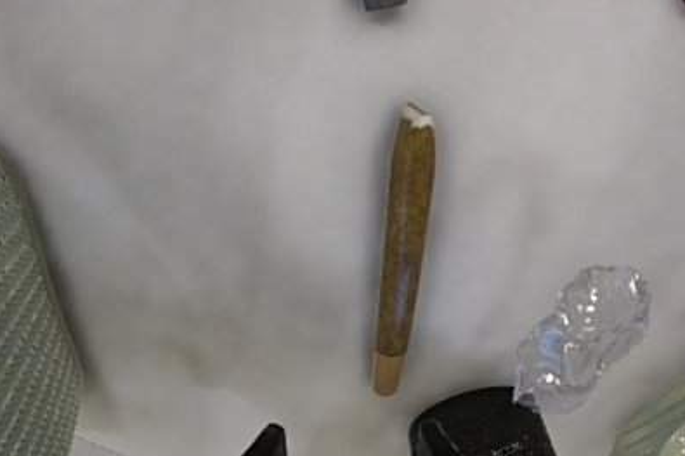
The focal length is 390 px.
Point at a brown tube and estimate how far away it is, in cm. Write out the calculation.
Location: (394, 306)
Edge pixels: (385, 227), (426, 233)
Size in the image = √((426 − 385)² + (233 − 227)²) = 41 px
Real size ≈ 1.3 cm
Distance from the camera = focal length × real size ÷ size in the image = 390 × 1.3 ÷ 41 = 12.4 cm
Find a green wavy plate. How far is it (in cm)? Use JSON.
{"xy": [670, 451], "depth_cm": 22.3}
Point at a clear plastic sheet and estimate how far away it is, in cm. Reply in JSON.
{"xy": [587, 304], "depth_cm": 13.3}
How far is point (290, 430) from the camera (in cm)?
19.4
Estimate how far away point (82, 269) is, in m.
0.15
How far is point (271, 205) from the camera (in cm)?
13.3
